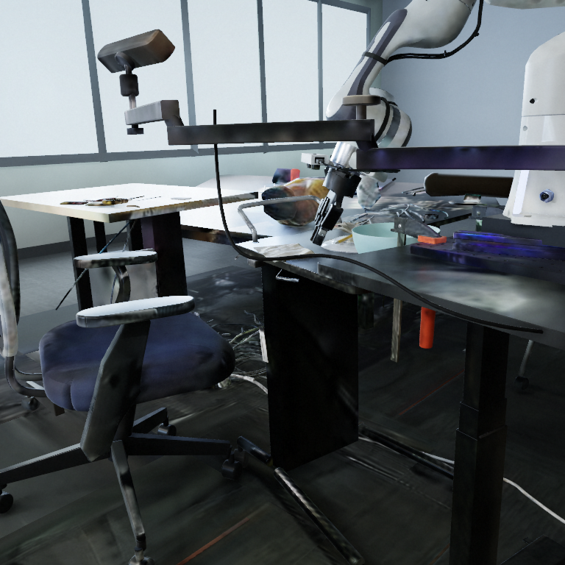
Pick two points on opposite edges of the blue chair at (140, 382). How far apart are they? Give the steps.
Physical size ≈ 48.2 cm
Endpoints: (6, 382), (220, 382)
Size in the image = 220 - 6 = 214 px
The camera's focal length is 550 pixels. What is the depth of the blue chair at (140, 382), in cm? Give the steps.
Depth = focal length × physical size / size in the image = 550 × 48.2 / 214 = 123.9 cm
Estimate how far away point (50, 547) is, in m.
1.338
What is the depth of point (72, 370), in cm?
122.7
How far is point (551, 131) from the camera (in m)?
0.721
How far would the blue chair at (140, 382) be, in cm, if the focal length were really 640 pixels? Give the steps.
Depth = focal length × physical size / size in the image = 640 × 48.2 / 214 = 144.1 cm
